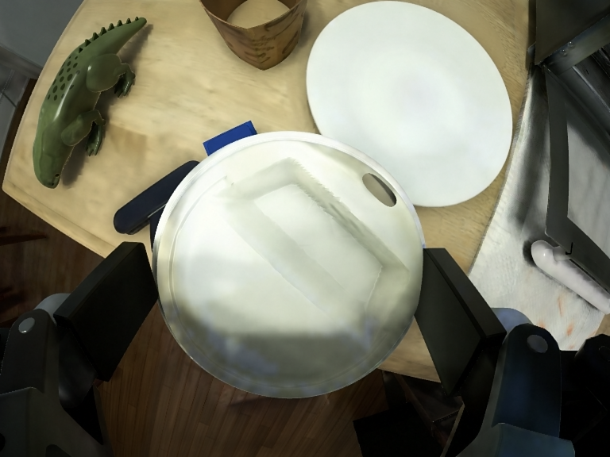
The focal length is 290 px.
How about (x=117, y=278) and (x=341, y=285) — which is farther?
(x=341, y=285)

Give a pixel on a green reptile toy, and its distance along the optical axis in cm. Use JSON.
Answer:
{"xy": [98, 52], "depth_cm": 14.0}

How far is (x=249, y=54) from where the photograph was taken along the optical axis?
0.558 ft

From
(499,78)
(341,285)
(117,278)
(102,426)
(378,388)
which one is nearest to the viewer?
(102,426)

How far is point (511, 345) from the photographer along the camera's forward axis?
3.6cm

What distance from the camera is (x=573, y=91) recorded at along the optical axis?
17.6cm

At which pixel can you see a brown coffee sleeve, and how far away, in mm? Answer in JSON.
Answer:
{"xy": [264, 56], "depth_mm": 173}

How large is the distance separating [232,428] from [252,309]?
1.479 m

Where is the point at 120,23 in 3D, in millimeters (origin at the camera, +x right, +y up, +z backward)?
(-147, 163, -152)

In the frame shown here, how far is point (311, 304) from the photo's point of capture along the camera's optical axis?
0.079 metres

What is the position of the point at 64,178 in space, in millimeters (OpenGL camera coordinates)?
(-216, 45, -191)

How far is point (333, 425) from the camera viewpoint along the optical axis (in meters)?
1.160

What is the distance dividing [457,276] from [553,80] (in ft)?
0.898

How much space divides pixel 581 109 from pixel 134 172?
421mm

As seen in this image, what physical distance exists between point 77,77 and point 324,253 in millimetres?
208

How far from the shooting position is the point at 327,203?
78 mm

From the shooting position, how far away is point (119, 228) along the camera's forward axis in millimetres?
181

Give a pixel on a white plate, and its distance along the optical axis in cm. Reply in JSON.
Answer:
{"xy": [418, 114], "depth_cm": 19.4}

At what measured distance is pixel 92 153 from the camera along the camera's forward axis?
191 mm
